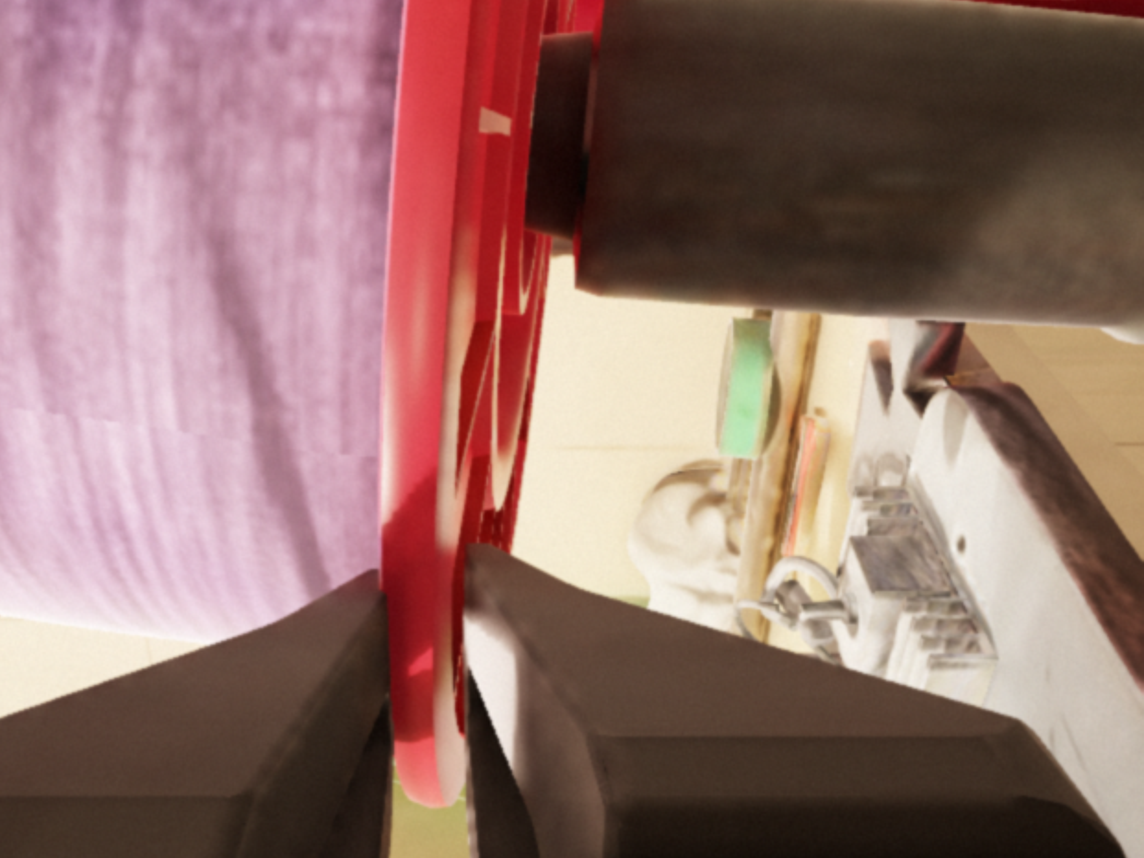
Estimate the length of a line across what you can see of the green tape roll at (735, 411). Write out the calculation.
Real size ≈ 8.5 cm
Opposite edges: (736, 458), (752, 318)
Size in the image = √((752 - 736)² + (458 - 318)²) = 141 px
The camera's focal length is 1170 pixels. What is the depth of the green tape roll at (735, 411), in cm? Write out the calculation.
Distance from the camera = focal length × real size / size in the image = 1170 × 8.5 / 141 = 70.5 cm
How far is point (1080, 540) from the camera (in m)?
0.324
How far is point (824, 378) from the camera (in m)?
0.666
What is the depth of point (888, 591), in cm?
38.6
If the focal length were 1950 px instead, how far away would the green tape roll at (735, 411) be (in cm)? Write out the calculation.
Distance from the camera = focal length × real size / size in the image = 1950 × 8.5 / 141 = 117.6 cm
